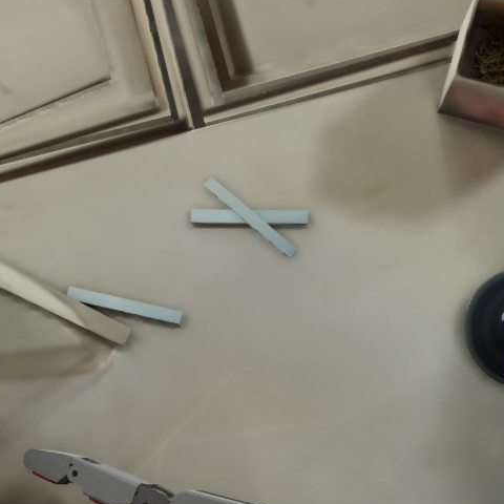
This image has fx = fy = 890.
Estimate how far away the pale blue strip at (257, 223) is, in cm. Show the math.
Physical size ≈ 12.0 cm
Opposite edges: (207, 180), (293, 254)
Size in the image = √((293 - 207)² + (254 - 180)²) = 113 px
Depth = focal length · physical size / size in the image = 890 · 12.0 / 113 = 94.5 cm
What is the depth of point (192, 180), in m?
0.95
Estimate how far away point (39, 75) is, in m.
1.01
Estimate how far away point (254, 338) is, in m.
0.91
